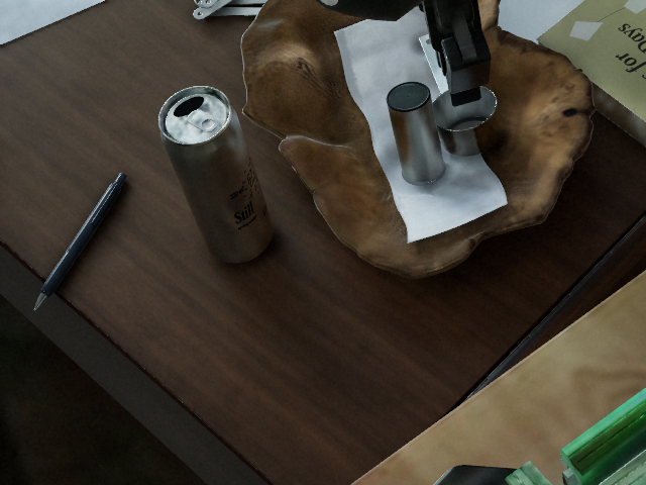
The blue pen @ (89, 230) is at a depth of 45.6 in.
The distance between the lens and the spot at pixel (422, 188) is 44.0 in.
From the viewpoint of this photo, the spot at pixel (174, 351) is 43.0 in away.
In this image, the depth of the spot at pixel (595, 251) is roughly 42.6 in.
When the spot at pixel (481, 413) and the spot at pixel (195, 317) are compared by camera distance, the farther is the spot at pixel (195, 317).
